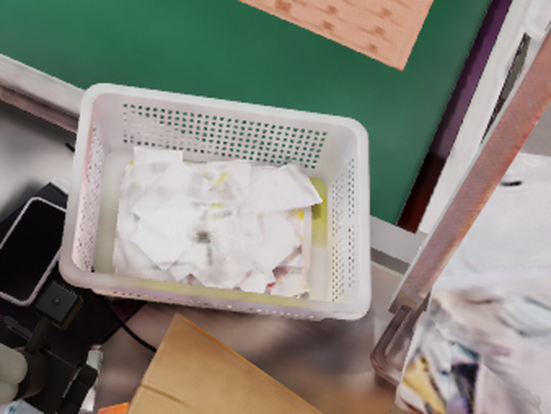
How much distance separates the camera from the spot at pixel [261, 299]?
1.56 m
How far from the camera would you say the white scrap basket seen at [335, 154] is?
1.75 m
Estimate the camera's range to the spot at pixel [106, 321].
1.63 m
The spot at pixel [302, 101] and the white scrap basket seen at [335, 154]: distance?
0.16 m
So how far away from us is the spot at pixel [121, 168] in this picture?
1.74 m
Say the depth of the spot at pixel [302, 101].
1.88 m
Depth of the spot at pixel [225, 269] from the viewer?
1.65 m
